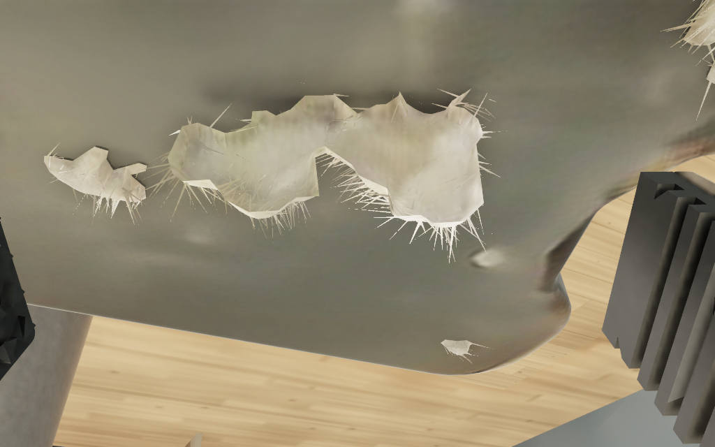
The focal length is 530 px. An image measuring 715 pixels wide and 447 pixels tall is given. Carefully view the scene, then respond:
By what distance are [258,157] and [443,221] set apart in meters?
0.041

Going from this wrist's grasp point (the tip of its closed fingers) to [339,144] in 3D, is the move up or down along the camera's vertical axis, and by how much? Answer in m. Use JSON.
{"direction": "up", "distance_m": 0.021}

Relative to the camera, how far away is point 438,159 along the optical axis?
0.362ft

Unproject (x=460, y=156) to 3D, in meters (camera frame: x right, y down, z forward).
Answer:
(0.021, -0.014, 0.107)

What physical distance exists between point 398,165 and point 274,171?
26mm

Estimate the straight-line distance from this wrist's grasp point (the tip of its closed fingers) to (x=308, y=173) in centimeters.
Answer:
3.6

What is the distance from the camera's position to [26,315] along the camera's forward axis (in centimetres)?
7.1

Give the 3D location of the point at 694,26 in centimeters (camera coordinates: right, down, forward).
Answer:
(6.6, -3.8, 10.4)

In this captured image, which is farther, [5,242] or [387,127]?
[387,127]

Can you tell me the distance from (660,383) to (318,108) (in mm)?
82

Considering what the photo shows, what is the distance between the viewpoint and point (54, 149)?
4.87 inches

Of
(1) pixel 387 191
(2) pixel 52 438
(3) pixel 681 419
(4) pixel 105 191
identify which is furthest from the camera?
(2) pixel 52 438

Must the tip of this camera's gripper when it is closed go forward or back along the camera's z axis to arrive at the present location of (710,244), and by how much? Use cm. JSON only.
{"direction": "back", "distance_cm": 1.7}

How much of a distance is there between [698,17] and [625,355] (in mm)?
72

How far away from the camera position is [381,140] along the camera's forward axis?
0.111m

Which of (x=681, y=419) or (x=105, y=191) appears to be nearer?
(x=681, y=419)

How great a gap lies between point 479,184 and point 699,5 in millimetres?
53

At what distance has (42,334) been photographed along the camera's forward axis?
1.158 feet

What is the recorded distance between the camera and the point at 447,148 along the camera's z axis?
0.362 ft

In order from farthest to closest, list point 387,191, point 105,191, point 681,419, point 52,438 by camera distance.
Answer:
point 52,438, point 105,191, point 387,191, point 681,419

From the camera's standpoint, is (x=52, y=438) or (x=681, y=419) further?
(x=52, y=438)

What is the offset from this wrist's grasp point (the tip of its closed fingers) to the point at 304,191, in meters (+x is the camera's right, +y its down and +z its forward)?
(-0.006, -0.011, 0.030)

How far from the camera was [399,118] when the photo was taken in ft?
0.375

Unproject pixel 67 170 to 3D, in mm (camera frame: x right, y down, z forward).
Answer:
(-68, -12, 125)

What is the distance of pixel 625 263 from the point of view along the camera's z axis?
69 mm

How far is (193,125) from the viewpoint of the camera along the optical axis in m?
0.109
